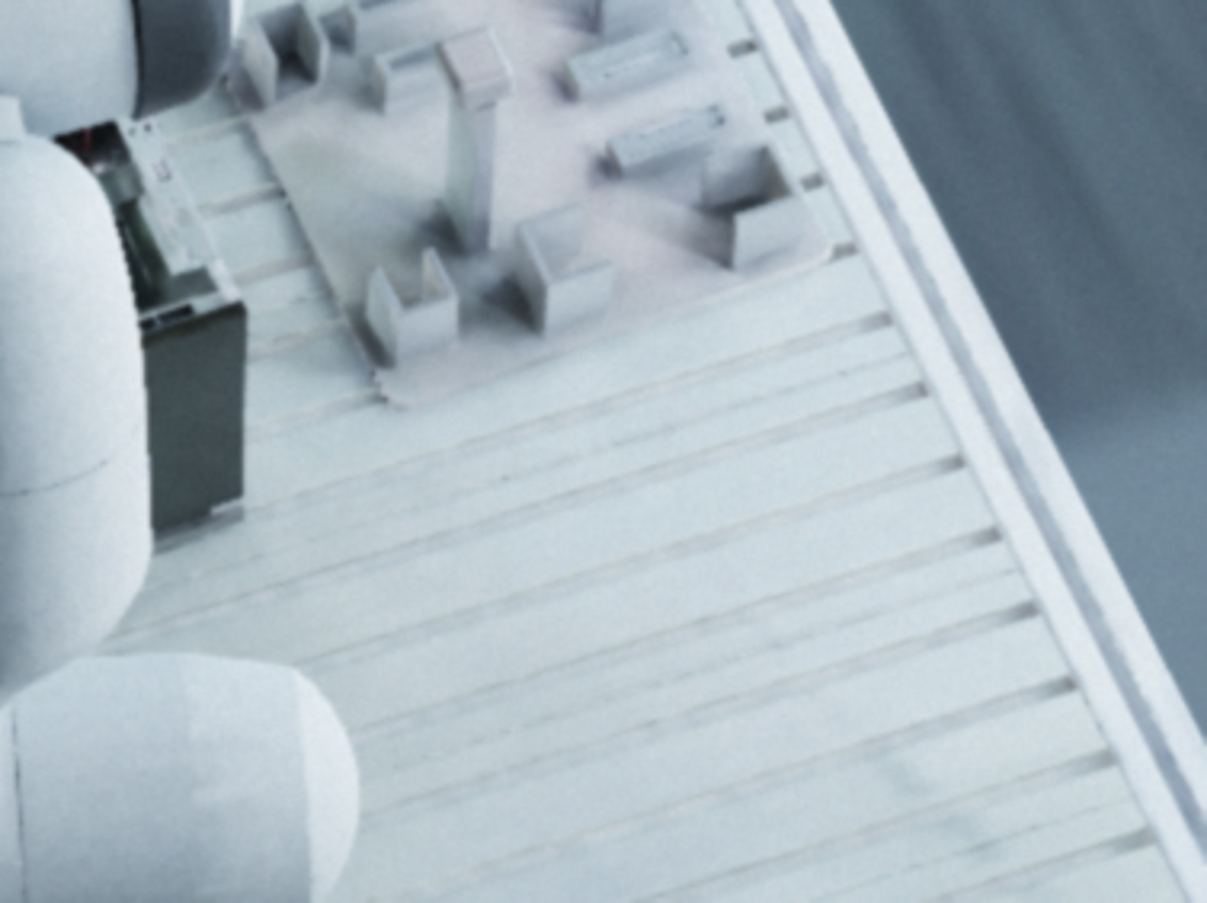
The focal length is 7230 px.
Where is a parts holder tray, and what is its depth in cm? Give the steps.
Location: (414, 180)
Edge pixels: (298, 224), (736, 69)
Size in pixels = √((736 - 298)² + (224 - 69)²) = 465 px
Real size ≈ 22.0 cm
Depth = focal length · real size / size in pixels = 7230 · 22.0 / 465 = 342.1 cm
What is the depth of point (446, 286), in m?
3.243
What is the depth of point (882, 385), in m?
3.262
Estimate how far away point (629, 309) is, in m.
3.282
